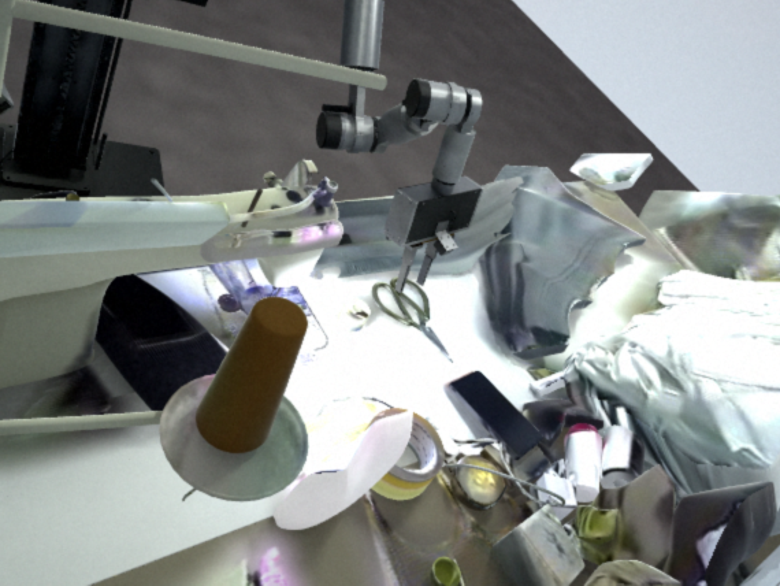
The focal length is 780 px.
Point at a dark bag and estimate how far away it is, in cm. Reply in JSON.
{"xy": [736, 515], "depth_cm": 94.1}
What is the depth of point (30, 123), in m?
1.624
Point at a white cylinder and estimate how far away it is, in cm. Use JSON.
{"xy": [587, 459], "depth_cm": 116.2}
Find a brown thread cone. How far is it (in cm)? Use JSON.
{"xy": [257, 363], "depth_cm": 53.9}
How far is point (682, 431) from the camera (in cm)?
116.0
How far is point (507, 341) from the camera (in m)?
1.329
